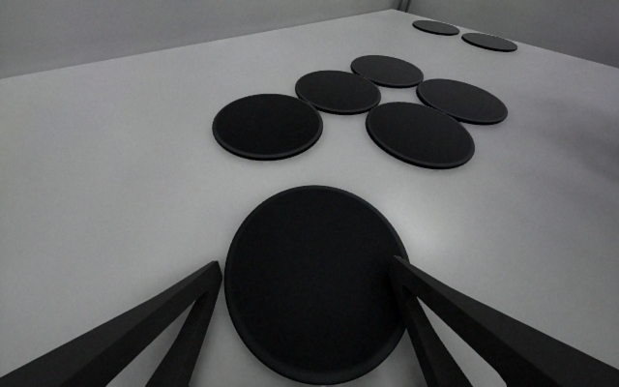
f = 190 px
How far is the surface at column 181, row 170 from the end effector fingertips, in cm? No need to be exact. 13 centimetres in a straight line.
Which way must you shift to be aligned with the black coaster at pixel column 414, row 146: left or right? Going by the photo, right.
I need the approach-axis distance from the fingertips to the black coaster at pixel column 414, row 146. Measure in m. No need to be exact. Around 0.10 metres forward.
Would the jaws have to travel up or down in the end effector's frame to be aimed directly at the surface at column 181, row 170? To aim directly at the surface at column 181, row 170, the end effector must shift, in its own frame, up.
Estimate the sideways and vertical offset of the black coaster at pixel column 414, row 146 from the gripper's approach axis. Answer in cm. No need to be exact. Go 11 centimetres to the right and 5 centimetres up.
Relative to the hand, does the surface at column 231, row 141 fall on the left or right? My answer: left.
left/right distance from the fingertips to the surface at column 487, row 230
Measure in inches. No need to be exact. My estimate is 5 inches to the right.
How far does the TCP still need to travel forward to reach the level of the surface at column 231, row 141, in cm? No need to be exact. 10 centimetres ahead.
